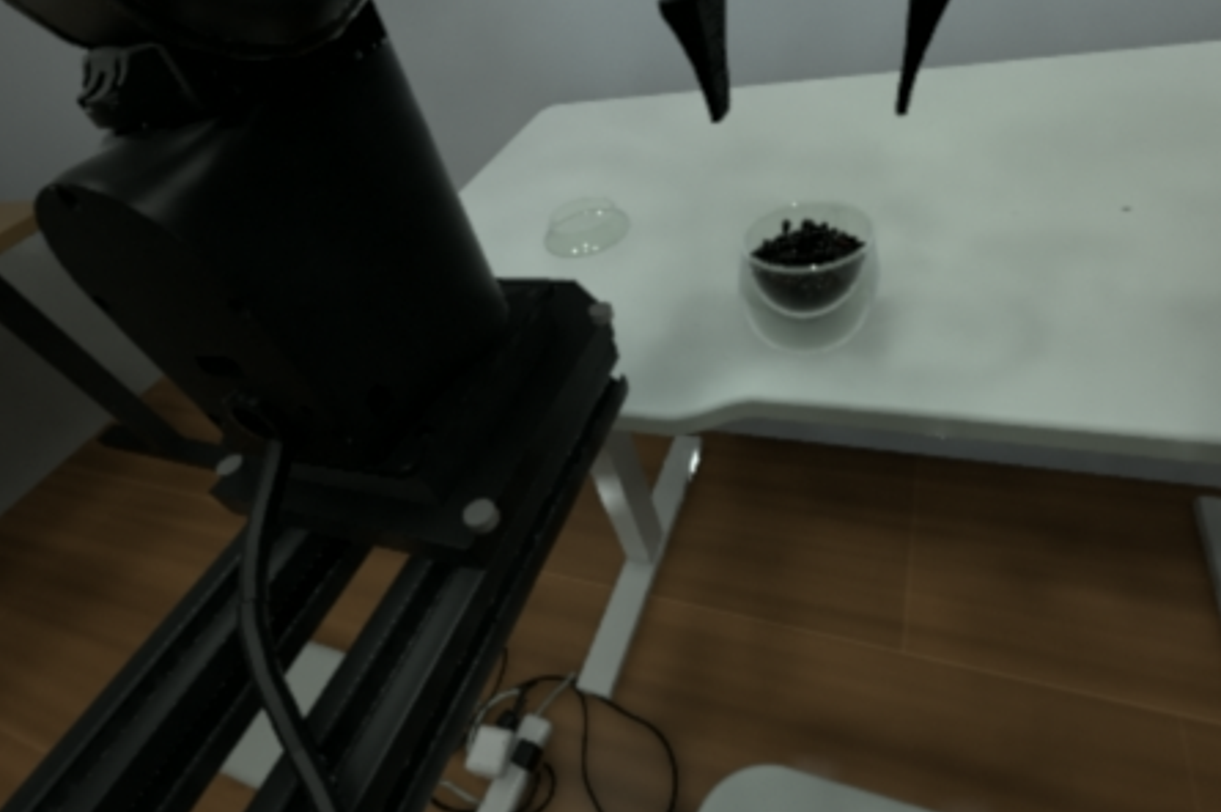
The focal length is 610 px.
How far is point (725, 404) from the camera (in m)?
0.43
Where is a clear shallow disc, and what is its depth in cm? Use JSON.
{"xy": [585, 234], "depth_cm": 58.2}
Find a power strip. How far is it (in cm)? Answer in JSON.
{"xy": [519, 774], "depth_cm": 97.8}
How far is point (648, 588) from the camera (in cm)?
116.9
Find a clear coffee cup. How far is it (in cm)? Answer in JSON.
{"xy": [824, 308], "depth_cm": 39.3}
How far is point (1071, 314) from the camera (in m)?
0.41
